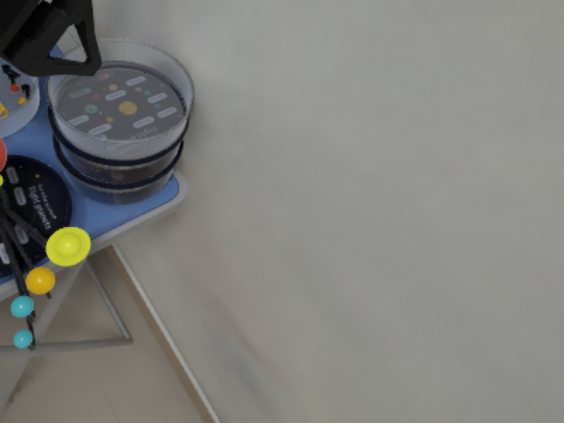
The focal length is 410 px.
Could you work out the distance between the round transparent container at x=126, y=193 and the clear round container at x=96, y=127? Answer: ~7 cm
I'd like the distance from the camera to the clear round container at x=96, y=127. Answer: ~34 cm
please estimate depth for the round transparent container at x=126, y=193 Answer: ~37 cm
